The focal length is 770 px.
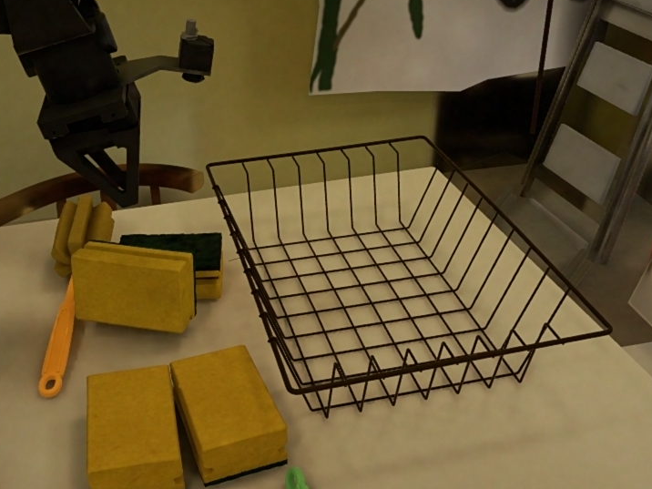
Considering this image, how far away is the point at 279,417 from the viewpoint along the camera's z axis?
56.6 cm

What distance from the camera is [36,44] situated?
53.4 cm

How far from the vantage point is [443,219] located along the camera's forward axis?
0.899m

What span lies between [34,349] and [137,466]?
217 mm

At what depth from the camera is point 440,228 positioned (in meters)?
0.881

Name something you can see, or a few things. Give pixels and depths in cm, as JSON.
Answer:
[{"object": "step ladder", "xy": [565, 174], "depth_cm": 231.8}, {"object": "black wire rack", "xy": [269, 314], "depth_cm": 64.3}]

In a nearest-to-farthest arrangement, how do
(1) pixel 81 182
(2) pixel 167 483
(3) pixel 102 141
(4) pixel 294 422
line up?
(2) pixel 167 483, (3) pixel 102 141, (4) pixel 294 422, (1) pixel 81 182

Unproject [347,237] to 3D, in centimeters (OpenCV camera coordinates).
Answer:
(2.3, -0.8, 86.1)

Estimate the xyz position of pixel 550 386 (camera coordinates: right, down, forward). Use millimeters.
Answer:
(189, 120, 661)

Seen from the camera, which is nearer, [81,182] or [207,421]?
[207,421]

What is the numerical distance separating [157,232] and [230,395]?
0.327 m

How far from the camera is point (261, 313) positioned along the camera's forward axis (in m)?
0.600

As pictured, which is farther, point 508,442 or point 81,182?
point 81,182

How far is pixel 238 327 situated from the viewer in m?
0.719

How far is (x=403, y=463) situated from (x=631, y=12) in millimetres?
1891

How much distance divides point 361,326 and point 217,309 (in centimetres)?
14.0

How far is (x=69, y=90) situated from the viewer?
22.18 inches

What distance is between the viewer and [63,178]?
1.313 metres
